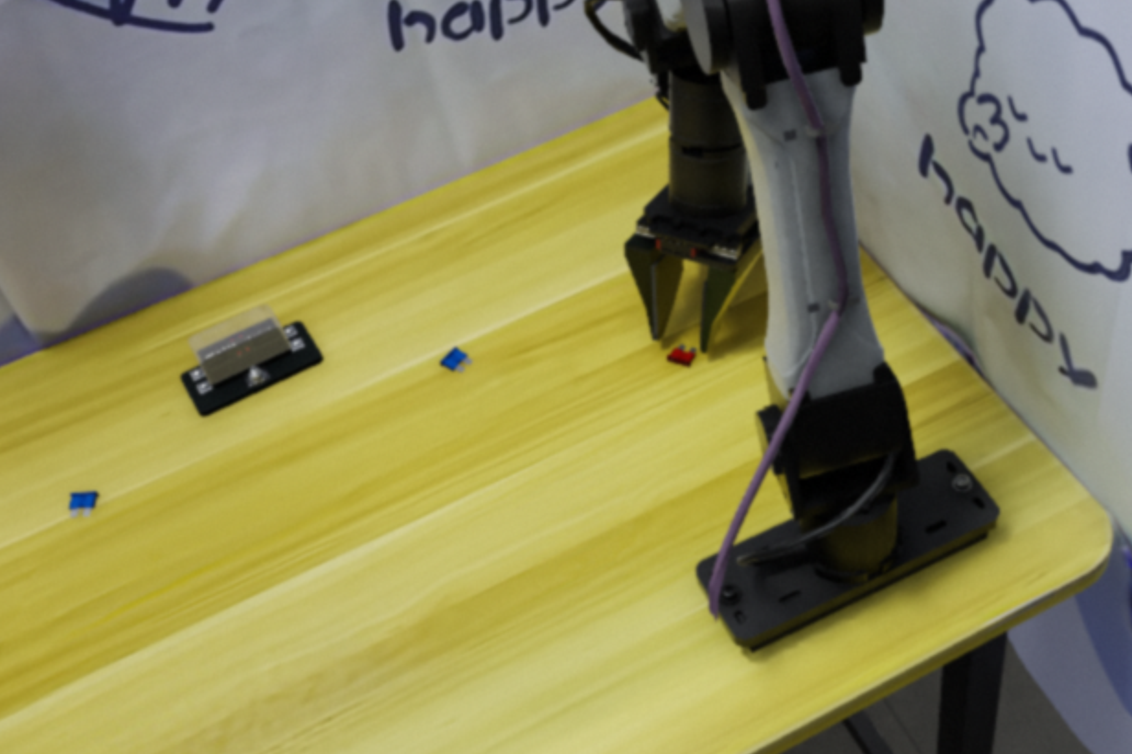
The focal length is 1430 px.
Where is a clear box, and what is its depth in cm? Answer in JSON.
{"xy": [214, 354], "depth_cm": 108.0}
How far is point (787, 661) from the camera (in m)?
0.92
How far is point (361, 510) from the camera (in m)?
1.02
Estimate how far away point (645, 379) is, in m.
1.08
